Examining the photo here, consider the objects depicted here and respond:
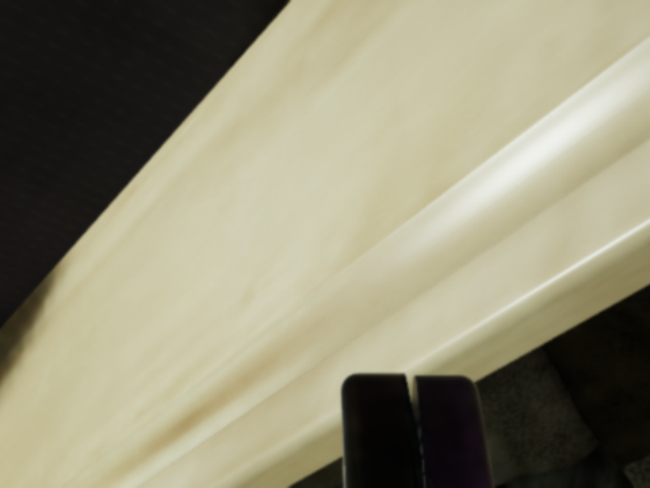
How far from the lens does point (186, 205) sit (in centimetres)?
41.0

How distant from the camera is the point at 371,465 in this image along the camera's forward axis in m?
0.095

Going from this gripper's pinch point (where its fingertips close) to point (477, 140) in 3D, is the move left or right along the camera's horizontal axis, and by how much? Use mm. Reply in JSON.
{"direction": "right", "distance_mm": 31}

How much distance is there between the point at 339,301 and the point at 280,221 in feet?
0.172

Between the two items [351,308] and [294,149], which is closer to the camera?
[351,308]

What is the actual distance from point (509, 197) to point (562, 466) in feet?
1.087

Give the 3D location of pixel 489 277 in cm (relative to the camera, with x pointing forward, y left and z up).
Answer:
(22.7, -3.9, -0.8)

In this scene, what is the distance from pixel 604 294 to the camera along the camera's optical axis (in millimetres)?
211

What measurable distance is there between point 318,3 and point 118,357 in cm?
16.9

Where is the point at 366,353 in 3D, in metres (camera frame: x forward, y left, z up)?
(0.257, -0.011, -0.029)

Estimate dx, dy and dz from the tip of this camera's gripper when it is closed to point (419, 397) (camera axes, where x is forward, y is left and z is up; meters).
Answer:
(-0.011, -0.001, 0.005)

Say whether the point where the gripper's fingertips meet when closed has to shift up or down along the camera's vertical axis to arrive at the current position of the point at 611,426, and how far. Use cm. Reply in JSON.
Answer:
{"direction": "down", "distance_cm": 7.1}

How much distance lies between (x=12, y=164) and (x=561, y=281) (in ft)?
3.848

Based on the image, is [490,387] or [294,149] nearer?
[294,149]

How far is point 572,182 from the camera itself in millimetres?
229

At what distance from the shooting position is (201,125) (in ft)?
1.416

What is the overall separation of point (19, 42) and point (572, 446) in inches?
32.99

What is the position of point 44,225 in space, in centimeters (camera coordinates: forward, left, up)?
(138.3, 40.5, 2.6)

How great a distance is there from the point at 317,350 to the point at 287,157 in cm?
8.1

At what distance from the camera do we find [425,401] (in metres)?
0.100

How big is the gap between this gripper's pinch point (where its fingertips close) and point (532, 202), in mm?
136

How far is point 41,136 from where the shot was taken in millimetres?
1235

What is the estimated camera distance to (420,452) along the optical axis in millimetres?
96

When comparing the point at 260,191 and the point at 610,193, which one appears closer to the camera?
the point at 610,193

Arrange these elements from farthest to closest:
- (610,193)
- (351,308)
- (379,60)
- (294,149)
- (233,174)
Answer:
(233,174) → (294,149) → (379,60) → (351,308) → (610,193)

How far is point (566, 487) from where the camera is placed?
21.02 inches

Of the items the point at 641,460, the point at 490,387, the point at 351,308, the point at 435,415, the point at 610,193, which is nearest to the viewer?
the point at 435,415
